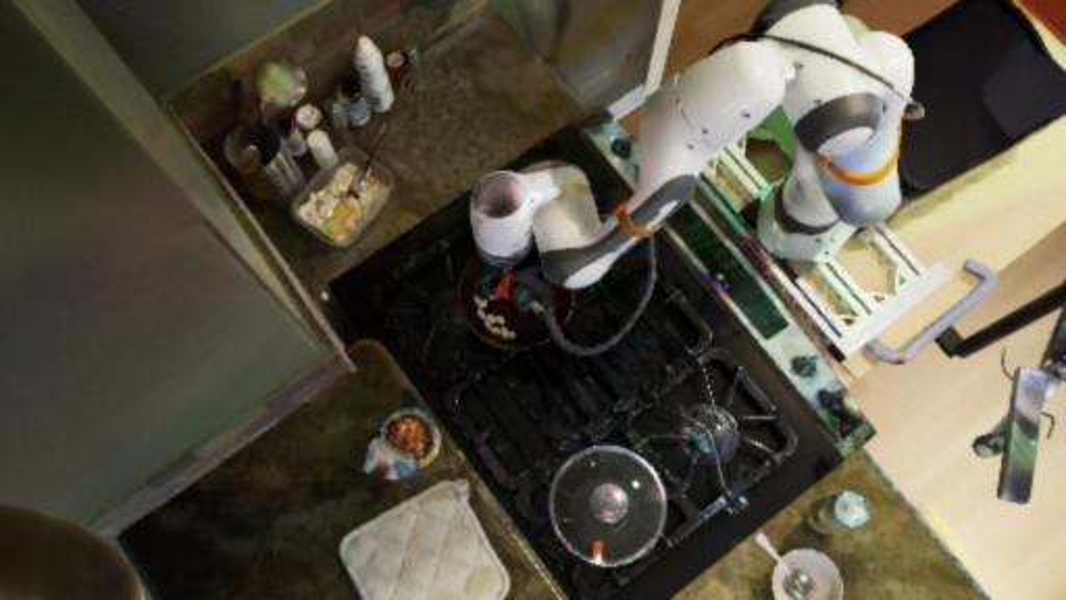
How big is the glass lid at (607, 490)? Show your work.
Real size ~ 19.1 cm
Edge pixels: (607, 445), (607, 566)
Size in the image = 566 - 445 = 121 px
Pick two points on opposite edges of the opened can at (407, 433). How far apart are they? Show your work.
Real size ~ 10.9 cm
Edge pixels: (393, 478), (416, 408)
Size in the image = sqrt((416 - 393)**2 + (478 - 408)**2) = 74 px
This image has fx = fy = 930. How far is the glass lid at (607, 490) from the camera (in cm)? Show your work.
Distance from the camera = focal length * real size / size in the image = 930 * 19.1 / 121 = 146.8 cm
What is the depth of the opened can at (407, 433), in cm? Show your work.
Distance from the camera = focal length * real size / size in the image = 930 * 10.9 / 74 = 137.0 cm
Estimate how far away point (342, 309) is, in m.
1.694
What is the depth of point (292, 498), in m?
1.427
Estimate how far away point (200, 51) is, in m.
1.462
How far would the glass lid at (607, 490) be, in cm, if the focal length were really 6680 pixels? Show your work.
Distance from the camera = focal length * real size / size in the image = 6680 * 19.1 / 121 = 1054.4 cm
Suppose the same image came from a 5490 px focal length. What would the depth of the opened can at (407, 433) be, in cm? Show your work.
Distance from the camera = focal length * real size / size in the image = 5490 * 10.9 / 74 = 808.7 cm
